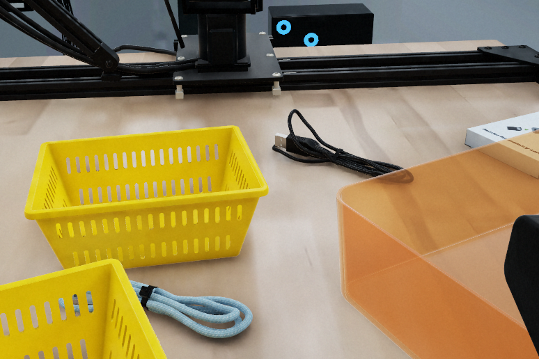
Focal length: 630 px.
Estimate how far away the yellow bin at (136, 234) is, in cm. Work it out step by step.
Physical size ≈ 15.1 cm
Opposite edges: (24, 210), (268, 189)
Size in pixels = sqrt((268 - 24)^2 + (210 - 189)^2) = 245 px
Depth = focal length * physical size / size in pixels = 630 * 15.1 / 245 = 38.8 cm
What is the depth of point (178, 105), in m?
0.710
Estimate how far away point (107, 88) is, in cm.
74.5
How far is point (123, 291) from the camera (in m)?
0.307
